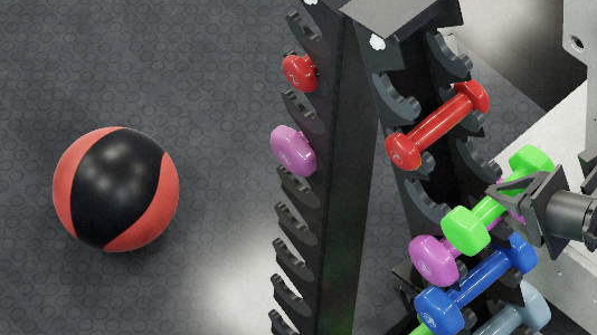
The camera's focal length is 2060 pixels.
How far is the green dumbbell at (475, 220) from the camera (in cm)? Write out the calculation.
Real size ≈ 7.6 cm
Opposite edges: (451, 244), (495, 201)
Size in the image = √((495 − 451)² + (244 − 201)²) = 62 px
Distance from the camera = focal length × real size ÷ size in the image = 2060 × 7.6 ÷ 62 = 252.5 cm
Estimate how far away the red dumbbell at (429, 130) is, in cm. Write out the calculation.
Real size ≈ 14.7 cm
Opposite edges: (391, 160), (484, 88)
Size in the image = √((484 − 391)² + (160 − 88)²) = 118 px
Distance from the camera = focal length × real size ÷ size in the image = 2060 × 14.7 ÷ 118 = 256.6 cm
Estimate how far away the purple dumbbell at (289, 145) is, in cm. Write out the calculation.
Real size ≈ 7.9 cm
Opposite edges: (277, 127), (310, 175)
Size in the image = √((310 − 277)² + (175 − 127)²) = 58 px
Distance from the camera = focal length × real size ÷ size in the image = 2060 × 7.9 ÷ 58 = 280.6 cm
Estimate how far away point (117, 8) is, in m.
4.110
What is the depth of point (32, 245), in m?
3.776
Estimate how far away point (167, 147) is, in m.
3.897
